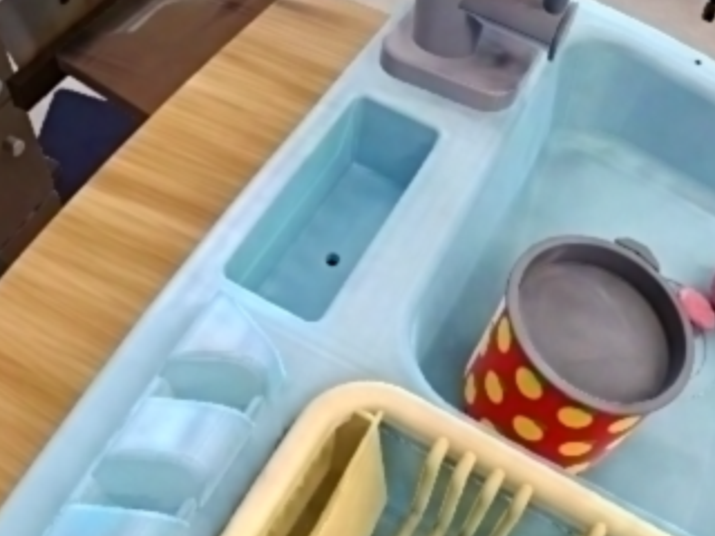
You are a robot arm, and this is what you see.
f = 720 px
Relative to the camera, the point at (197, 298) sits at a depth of 20.6 cm.
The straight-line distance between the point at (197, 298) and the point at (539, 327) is 10.5 cm.
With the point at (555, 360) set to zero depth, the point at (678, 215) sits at 11.3 cm.
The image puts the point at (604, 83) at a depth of 32.3 cm.
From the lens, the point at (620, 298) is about 23.1 cm away.
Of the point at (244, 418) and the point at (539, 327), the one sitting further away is the point at (539, 327).
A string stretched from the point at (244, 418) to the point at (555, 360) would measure 9.7 cm.
